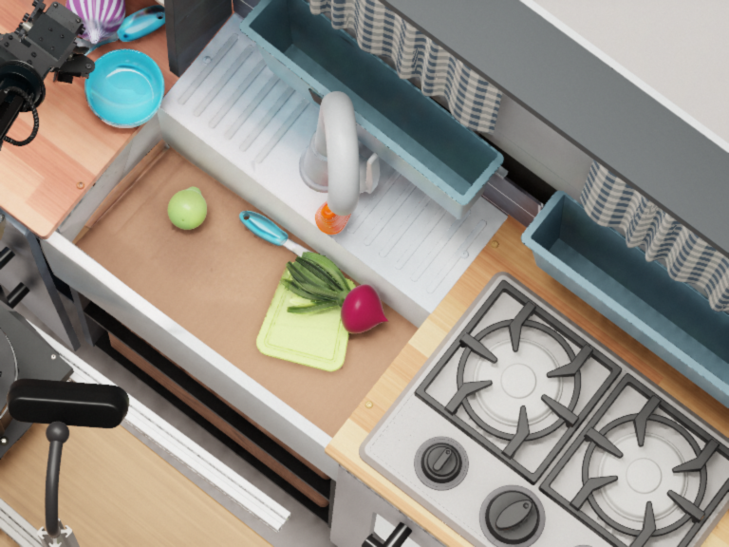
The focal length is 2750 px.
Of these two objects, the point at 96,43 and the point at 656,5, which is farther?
the point at 656,5

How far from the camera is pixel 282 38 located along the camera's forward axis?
2.47 m

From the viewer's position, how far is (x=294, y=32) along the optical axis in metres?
2.47

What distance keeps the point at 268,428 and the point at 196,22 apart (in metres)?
0.41

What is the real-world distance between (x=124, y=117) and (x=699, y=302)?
1.859 feet

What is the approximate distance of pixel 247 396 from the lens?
99.47 inches

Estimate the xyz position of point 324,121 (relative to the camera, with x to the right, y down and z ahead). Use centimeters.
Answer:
(-3.4, -12.9, 232.7)

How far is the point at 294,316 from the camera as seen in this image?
2.60 meters

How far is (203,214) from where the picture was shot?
260.5 centimetres

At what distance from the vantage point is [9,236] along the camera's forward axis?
2617mm

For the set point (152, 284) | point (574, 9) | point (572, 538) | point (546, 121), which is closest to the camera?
point (546, 121)

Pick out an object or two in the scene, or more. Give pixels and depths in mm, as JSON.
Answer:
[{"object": "utensil", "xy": [264, 227], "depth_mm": 2607}, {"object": "blue bowl", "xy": [137, 93], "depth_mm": 2544}, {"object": "green pear", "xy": [190, 207], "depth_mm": 2596}, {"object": "tap spout", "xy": [341, 144], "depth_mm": 2306}]

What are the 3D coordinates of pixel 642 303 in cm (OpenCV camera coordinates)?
(24.8, 2.7, 245.9)

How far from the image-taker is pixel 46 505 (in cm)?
209.2

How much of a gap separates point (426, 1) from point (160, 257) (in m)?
0.67

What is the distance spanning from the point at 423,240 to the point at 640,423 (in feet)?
0.85

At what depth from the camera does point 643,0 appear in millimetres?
3139

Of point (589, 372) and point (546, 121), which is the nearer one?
point (546, 121)
